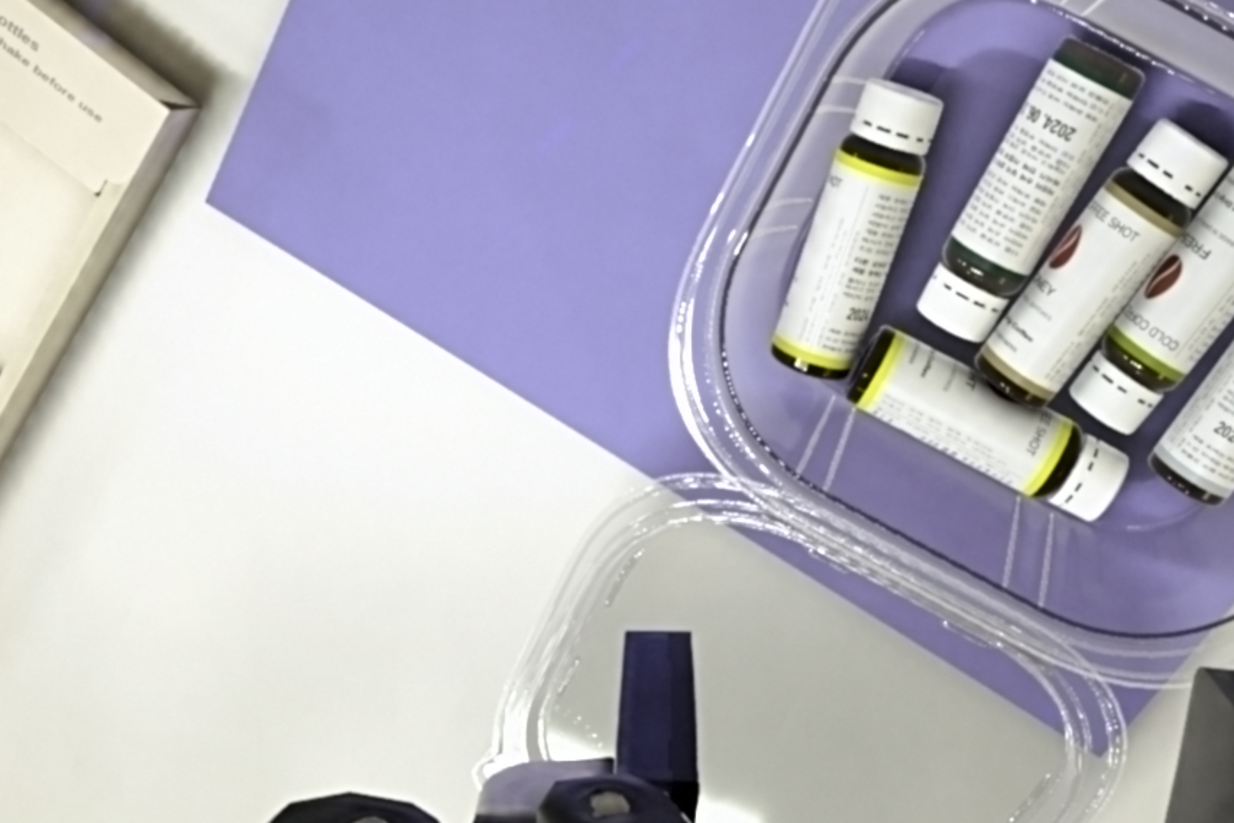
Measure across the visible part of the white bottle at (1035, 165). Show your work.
True span ≈ 2.3 cm
Endpoints: (1001, 146), (1079, 190)
Span in pixels = √((1079 − 1001)² + (190 − 146)²) = 90 px
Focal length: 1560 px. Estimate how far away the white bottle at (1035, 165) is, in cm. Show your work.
Depth = focal length × true span / span in pixels = 1560 × 2.3 / 90 = 39.9 cm
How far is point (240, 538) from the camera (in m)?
0.522
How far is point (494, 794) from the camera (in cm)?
13.5
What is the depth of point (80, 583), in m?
0.541
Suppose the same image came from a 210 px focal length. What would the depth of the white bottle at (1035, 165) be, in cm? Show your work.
Depth = focal length × true span / span in pixels = 210 × 2.3 / 90 = 5.4 cm
